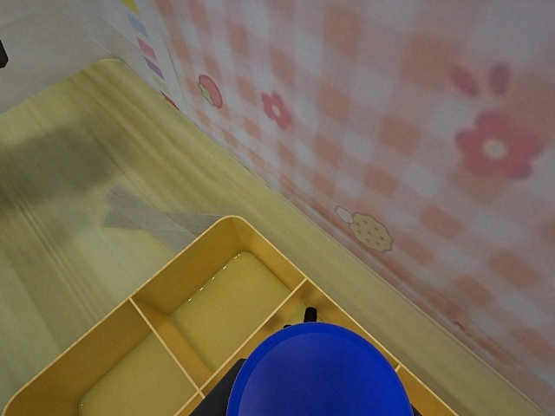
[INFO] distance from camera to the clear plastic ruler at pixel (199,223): 35.3 centimetres
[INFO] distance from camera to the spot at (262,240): 26.2 centimetres
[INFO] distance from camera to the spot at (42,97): 47.9 centimetres
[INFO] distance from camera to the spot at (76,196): 38.6 centimetres
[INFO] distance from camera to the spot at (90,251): 34.9 centimetres
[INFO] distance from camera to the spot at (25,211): 37.9 centimetres
